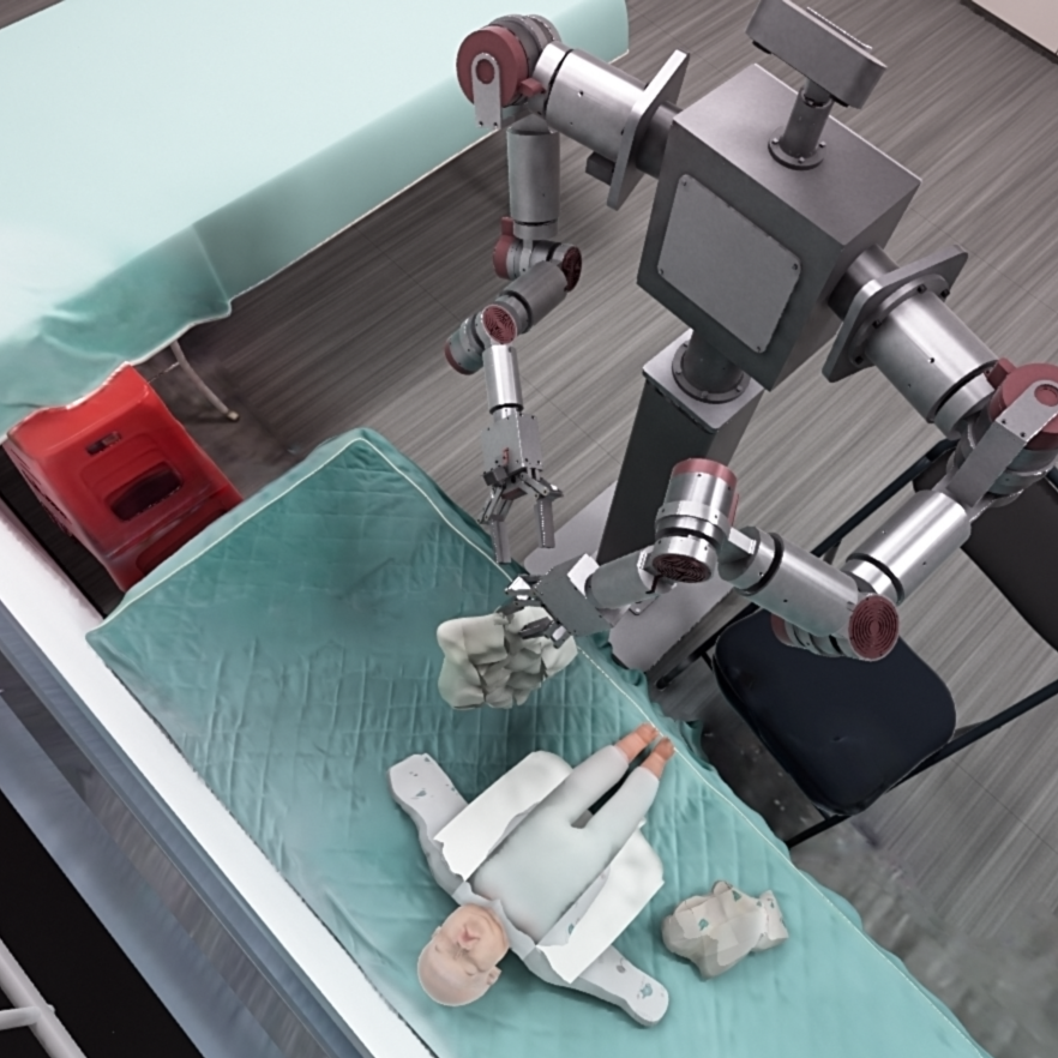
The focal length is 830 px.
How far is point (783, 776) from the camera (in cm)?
201.0
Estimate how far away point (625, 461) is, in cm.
166.0
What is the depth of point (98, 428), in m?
1.59
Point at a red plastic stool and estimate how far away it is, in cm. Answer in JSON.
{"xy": [128, 404], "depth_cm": 161.2}
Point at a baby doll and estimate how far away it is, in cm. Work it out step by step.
Position in the image: (563, 879)
Opposite edges: (429, 867), (662, 874)
Size in the image = √((662 - 429)² + (874 - 867)²) = 233 px
Real size ≈ 33.8 cm
Depth = focal length · real size / size in the image = 830 · 33.8 / 233 = 120.4 cm
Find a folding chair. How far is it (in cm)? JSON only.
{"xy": [848, 726], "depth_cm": 164.3}
